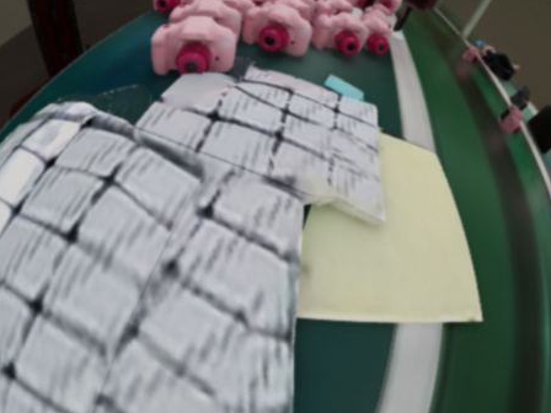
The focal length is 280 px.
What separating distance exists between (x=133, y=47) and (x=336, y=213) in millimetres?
310

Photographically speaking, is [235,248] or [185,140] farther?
[185,140]

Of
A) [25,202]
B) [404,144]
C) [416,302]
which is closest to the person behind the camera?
[25,202]

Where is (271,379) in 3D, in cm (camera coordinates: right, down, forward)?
(-0.1, 8.7, 12.1)

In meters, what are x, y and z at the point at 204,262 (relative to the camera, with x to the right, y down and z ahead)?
(-0.038, 0.030, 0.142)

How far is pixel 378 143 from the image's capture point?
261 millimetres

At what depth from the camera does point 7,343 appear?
0.268 feet

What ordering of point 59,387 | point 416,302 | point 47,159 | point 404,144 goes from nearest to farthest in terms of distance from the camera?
point 59,387
point 47,159
point 416,302
point 404,144

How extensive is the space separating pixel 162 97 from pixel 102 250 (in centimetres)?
13.7

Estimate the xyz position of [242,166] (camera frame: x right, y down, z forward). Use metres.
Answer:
(-0.022, -0.027, 0.184)

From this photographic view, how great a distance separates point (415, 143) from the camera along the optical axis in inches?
11.52

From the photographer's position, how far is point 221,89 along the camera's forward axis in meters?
0.226

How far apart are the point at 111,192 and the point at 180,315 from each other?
8.2 centimetres

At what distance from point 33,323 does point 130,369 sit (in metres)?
0.059

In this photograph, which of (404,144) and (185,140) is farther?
(404,144)

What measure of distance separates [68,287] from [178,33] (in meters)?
0.234

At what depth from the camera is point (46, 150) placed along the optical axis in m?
0.147

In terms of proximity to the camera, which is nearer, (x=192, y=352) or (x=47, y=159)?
(x=192, y=352)

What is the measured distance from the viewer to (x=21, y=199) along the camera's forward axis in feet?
0.406

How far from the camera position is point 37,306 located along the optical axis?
9.9 centimetres

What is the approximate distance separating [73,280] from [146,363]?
5.7cm

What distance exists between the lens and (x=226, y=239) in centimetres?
15.3

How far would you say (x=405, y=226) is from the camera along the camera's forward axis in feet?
0.733
